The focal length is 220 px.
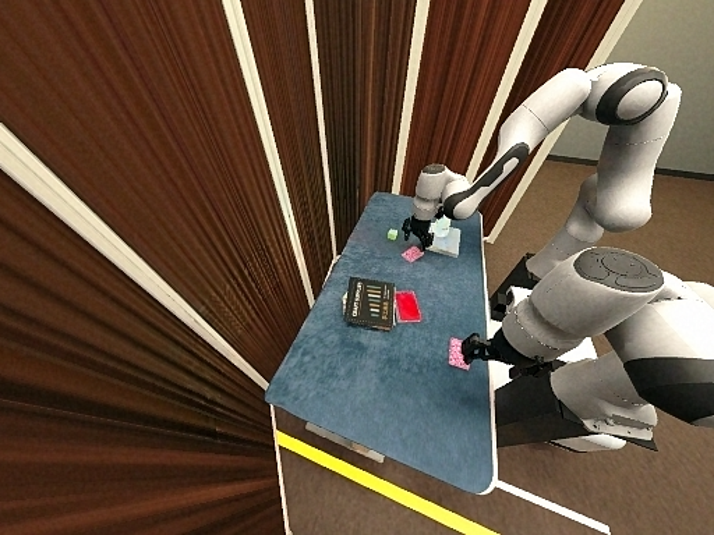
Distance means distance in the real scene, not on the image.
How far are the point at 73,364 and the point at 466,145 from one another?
1833mm

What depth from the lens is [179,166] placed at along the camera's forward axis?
527 millimetres

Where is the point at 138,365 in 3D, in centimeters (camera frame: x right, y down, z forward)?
(-42.2, 19.0, 43.1)

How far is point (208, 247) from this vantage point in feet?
2.160

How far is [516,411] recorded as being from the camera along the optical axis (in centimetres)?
77.8

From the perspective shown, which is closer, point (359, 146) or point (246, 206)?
point (246, 206)

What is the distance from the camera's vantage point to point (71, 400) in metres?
0.304

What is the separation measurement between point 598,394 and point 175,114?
118.4 centimetres

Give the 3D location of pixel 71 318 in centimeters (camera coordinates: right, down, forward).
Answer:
(-43.0, 7.7, 33.6)

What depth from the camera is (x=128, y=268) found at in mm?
466

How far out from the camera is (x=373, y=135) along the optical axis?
4.452 feet

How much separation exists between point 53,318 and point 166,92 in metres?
0.466

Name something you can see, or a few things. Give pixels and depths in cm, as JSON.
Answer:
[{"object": "black packaging card", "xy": [360, 308], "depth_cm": 78.6}, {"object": "white book", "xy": [442, 245], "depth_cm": 101.9}]

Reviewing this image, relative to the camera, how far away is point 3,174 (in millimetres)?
302

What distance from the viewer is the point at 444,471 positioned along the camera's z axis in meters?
0.528

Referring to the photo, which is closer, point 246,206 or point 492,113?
point 246,206

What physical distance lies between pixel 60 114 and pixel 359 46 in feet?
3.769
